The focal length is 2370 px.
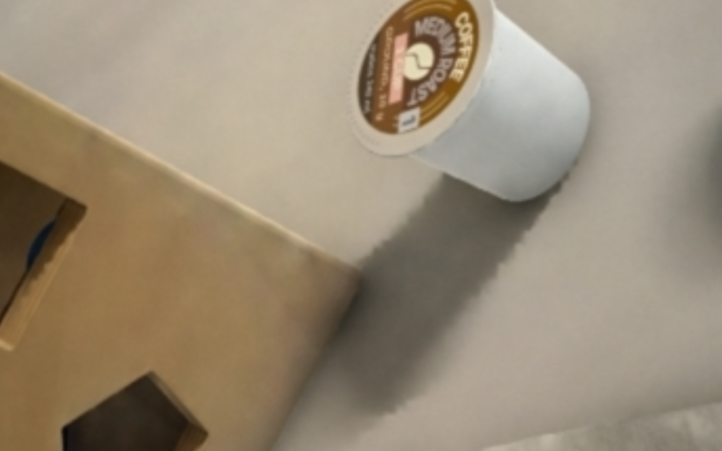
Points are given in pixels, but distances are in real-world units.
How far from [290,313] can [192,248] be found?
38 mm

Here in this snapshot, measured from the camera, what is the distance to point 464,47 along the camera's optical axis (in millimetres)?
564

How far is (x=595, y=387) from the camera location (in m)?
0.56

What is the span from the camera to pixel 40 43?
776 millimetres

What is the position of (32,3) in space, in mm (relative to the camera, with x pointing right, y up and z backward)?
(-108, 73, -789)

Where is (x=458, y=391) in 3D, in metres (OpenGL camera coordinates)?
(0.024, -0.041, -0.585)

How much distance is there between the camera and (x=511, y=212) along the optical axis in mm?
597

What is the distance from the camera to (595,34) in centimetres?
60.1

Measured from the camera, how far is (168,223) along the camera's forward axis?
58.3 cm

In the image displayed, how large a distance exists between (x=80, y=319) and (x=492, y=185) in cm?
10.5

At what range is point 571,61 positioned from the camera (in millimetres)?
603

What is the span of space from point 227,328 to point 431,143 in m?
0.08

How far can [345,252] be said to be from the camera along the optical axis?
2.081 feet

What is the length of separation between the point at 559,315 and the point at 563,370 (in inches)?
0.59

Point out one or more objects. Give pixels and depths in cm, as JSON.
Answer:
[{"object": "coffee pod", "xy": [446, 114], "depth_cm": 56.0}]
